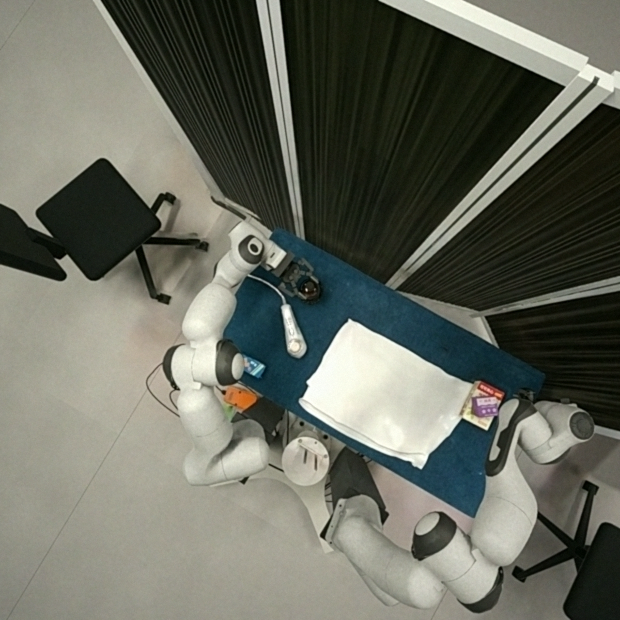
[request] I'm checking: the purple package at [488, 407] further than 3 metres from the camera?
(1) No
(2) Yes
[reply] (1) No
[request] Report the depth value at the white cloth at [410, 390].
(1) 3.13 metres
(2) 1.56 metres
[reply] (2) 1.56 metres
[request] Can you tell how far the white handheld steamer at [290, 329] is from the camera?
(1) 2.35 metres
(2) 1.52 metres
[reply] (2) 1.52 metres
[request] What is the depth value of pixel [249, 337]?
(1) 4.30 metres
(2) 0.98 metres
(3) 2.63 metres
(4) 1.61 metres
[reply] (4) 1.61 metres
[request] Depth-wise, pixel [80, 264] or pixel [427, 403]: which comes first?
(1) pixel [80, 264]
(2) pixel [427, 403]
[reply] (2) pixel [427, 403]
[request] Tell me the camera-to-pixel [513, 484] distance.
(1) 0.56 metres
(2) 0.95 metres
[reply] (2) 0.95 metres
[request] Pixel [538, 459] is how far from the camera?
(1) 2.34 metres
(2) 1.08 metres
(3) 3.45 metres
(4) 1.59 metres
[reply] (2) 1.08 metres
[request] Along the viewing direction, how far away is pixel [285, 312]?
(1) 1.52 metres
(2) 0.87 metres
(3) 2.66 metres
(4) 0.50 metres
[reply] (1) 1.52 metres
